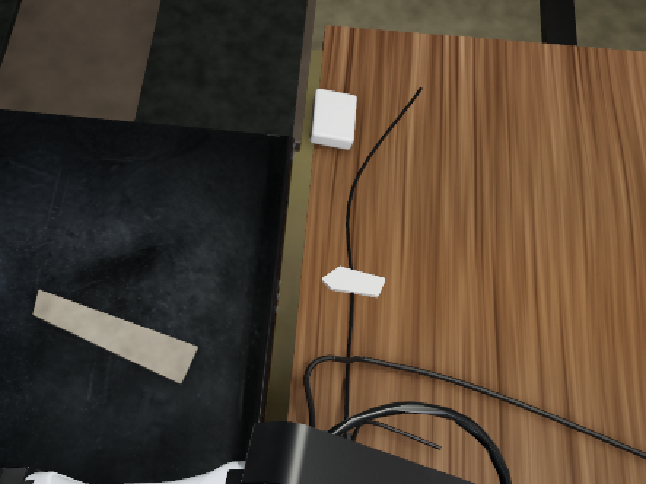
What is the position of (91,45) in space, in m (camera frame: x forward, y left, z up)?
(1.024, 0.290, 0.243)

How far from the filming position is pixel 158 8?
1.066 metres

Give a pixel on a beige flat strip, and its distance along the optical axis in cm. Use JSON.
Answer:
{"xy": [124, 334], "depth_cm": 80.9}

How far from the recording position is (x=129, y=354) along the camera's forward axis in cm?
79.8

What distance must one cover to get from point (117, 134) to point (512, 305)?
47.7 cm

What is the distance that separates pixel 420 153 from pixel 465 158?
0.172ft

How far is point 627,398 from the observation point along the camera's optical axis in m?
0.873

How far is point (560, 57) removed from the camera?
1.108 meters

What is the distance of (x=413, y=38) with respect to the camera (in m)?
1.104

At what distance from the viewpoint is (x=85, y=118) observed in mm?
949

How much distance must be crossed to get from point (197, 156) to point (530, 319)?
0.402 metres

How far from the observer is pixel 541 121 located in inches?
41.38

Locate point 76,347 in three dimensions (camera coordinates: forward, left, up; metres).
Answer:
(0.801, 0.248, -0.106)

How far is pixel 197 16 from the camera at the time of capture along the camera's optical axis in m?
1.047

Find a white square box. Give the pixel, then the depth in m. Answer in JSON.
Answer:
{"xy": [337, 123], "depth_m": 0.993}
